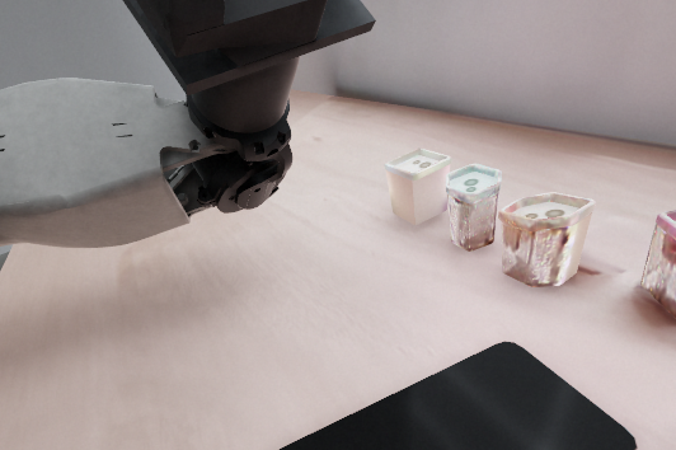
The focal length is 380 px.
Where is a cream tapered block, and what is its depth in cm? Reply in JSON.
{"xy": [417, 178], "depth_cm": 30.5}
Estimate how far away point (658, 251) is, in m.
0.206
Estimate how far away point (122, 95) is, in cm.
23.9
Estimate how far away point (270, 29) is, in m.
0.152
